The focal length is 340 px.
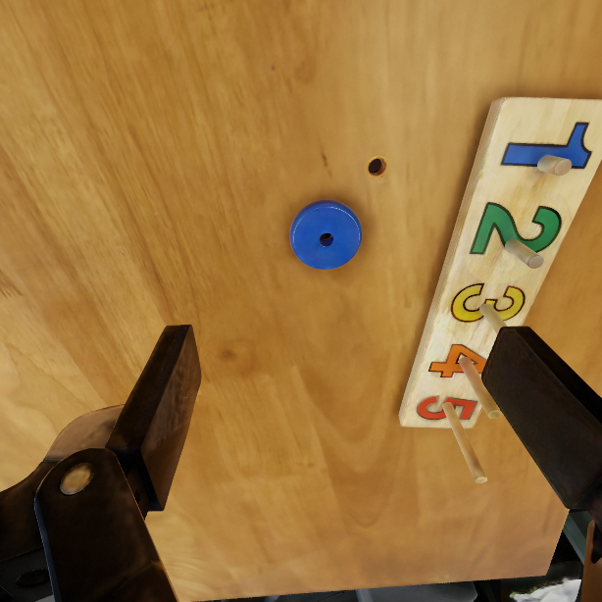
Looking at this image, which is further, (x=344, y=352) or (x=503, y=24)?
(x=344, y=352)

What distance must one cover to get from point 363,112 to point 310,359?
6.10 inches

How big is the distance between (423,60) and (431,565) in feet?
1.657

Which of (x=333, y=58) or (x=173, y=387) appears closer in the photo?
(x=173, y=387)

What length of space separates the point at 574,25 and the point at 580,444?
0.168 metres

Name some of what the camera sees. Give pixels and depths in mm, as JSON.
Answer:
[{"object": "wooden peg rack", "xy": [512, 239], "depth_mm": 177}, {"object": "blue disk", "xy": [350, 227], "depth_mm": 172}]

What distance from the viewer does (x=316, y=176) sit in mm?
169

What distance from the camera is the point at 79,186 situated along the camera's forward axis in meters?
0.168

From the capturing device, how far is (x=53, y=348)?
0.227 m

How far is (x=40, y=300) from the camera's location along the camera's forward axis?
0.675 ft

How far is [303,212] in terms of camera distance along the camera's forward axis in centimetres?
16.9

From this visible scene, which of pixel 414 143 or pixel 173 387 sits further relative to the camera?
pixel 414 143

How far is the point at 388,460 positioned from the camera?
0.998 feet

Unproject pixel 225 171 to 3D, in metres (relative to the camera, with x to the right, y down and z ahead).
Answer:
(-0.039, -0.067, 0.166)

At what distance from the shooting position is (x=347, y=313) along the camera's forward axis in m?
0.217

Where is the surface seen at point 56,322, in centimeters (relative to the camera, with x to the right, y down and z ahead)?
(-16.1, 1.3, 21.5)

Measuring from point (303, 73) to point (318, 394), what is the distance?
0.205 m

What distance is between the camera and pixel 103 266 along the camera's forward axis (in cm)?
19.4
